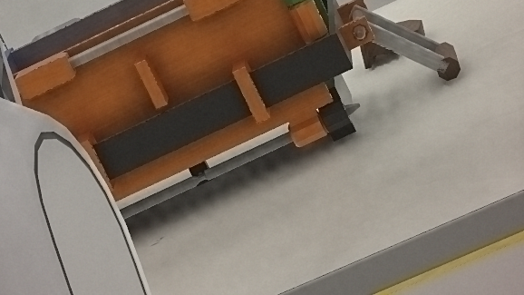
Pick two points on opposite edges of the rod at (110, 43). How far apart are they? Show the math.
Real size: about 7.2 cm
Endpoints: (69, 63), (186, 9)
Size in the image = sqrt((186 - 69)^2 + (63 - 9)^2) = 129 px
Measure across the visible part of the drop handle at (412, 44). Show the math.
Real size: about 7.2 cm
Endpoints: (350, 13), (460, 68)
Size in the image = sqrt((460 - 350)^2 + (68 - 13)^2) = 123 px
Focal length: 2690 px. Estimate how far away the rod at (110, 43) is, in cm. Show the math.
Depth = focal length * real size / size in the image = 2690 * 7.2 / 129 = 150.1 cm
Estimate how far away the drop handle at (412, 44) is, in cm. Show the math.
Depth = focal length * real size / size in the image = 2690 * 7.2 / 123 = 157.5 cm
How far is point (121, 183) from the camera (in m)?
1.514
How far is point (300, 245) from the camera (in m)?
1.337
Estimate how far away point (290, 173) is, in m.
1.494
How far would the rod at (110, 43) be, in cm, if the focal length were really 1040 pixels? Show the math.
Depth = focal length * real size / size in the image = 1040 * 7.2 / 129 = 58.0 cm
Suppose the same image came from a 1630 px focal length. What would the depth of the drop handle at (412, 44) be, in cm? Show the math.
Depth = focal length * real size / size in the image = 1630 * 7.2 / 123 = 95.4 cm
